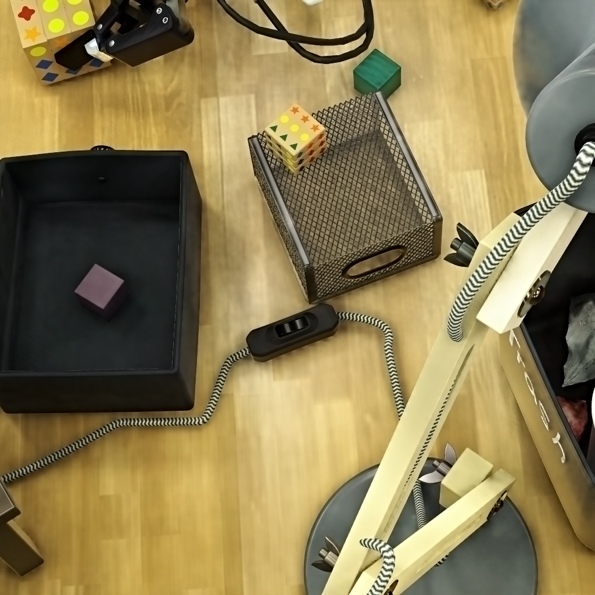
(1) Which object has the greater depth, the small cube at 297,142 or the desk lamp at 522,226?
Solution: the small cube
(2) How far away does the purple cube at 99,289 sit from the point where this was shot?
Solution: 100.9 cm
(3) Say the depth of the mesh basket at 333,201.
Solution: 99.6 cm
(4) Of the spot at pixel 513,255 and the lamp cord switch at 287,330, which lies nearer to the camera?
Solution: the spot at pixel 513,255
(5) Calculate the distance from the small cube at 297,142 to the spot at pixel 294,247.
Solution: 7.0 cm
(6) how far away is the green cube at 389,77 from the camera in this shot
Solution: 107.0 cm
